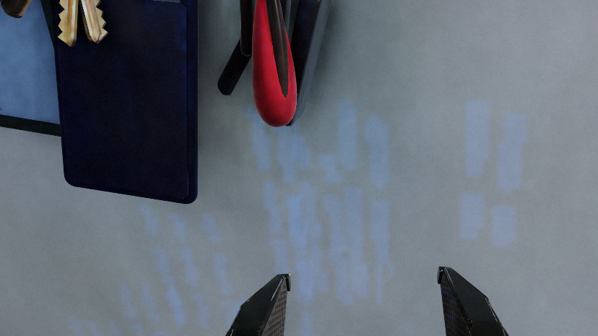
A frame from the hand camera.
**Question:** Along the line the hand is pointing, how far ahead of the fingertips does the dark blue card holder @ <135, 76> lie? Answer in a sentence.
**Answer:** The remaining forward travel before the fingers are even with the dark blue card holder @ <135, 76> is 99 mm.

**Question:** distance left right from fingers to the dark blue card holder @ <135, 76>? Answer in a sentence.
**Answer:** To line the gripper up with the dark blue card holder @ <135, 76>, it needs to move 104 mm left.

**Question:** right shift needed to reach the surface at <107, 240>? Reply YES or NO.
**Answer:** NO

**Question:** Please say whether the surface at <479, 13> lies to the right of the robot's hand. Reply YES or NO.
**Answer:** YES

